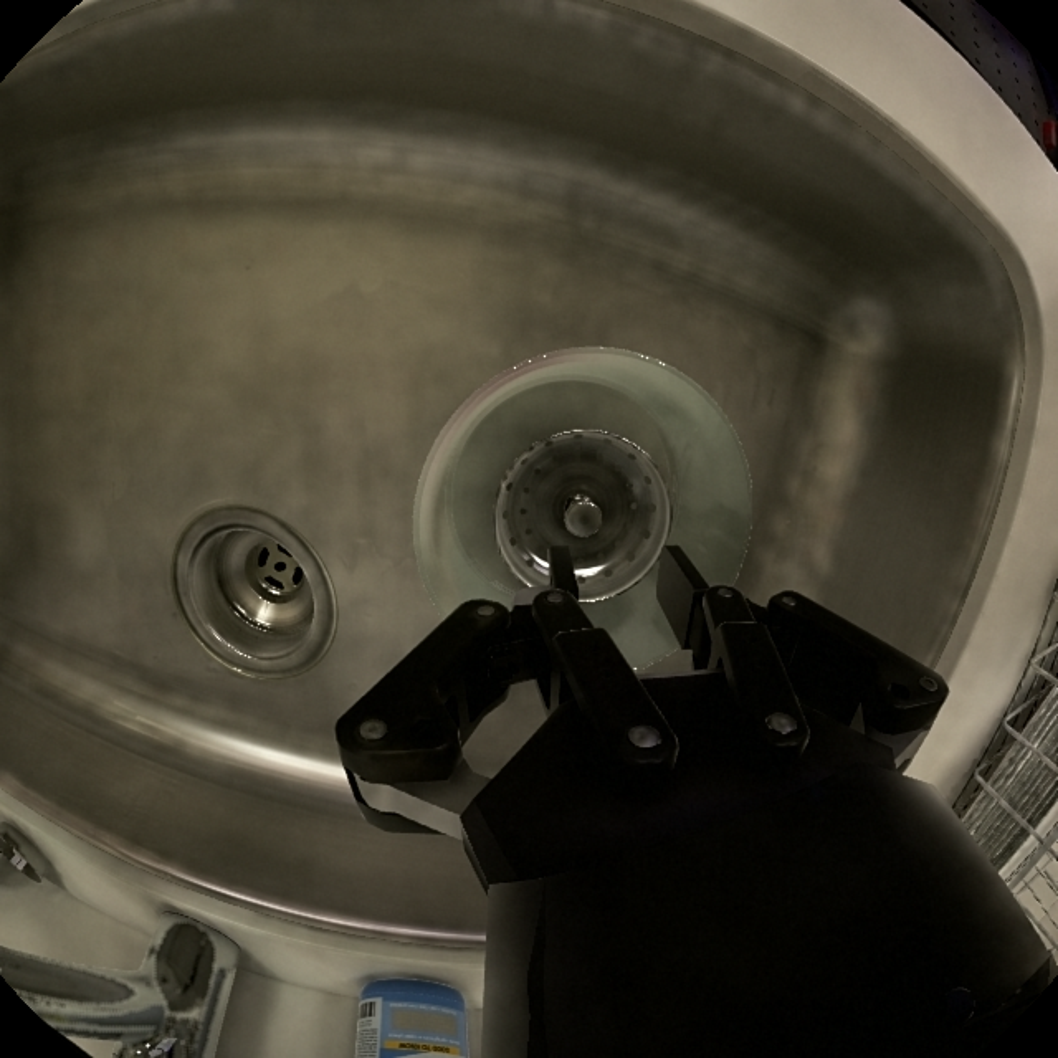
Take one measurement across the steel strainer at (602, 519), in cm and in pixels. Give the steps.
True size ≈ 8.1 cm
Edge pixels: (499, 487), (667, 540)
Apparent size = sqrt((667 - 499)^2 + (540 - 487)^2) = 176 px
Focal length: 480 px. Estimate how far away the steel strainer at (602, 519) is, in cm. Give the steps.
Distance = focal length * true size / apparent size = 480 * 8.1 / 176 = 22.1 cm
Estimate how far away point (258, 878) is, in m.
0.19
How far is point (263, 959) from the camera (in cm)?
17.8
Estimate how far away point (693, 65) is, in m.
0.10
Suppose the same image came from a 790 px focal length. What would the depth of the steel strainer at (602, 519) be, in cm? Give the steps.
Distance = focal length * true size / apparent size = 790 * 8.1 / 176 = 36.4 cm
